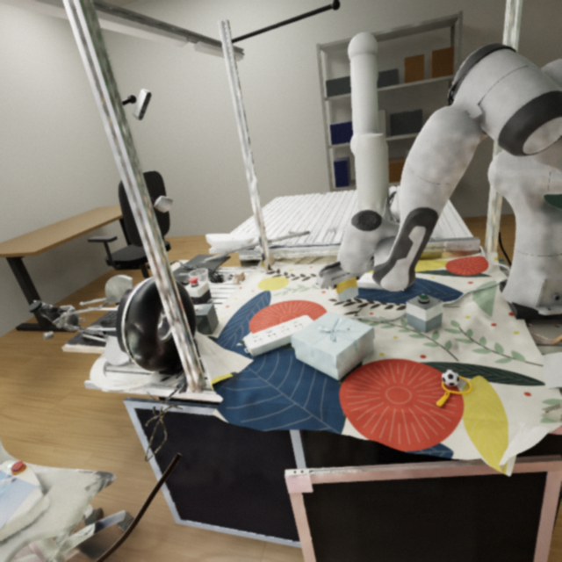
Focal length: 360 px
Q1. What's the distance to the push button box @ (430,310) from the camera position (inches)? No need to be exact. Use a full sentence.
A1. The estimated depth of the push button box @ (430,310) from the camera is 37 in.

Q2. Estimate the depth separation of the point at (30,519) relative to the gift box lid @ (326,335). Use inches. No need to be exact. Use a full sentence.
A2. In this image, the point at (30,519) is behind the gift box lid @ (326,335) by roughly 5 in.

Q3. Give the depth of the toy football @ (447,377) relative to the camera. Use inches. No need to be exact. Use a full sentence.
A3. The camera sees the toy football @ (447,377) at a depth of 30 in.

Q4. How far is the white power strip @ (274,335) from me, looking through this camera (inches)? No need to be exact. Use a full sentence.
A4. The z-distance from the camera to the white power strip @ (274,335) is 40 in.

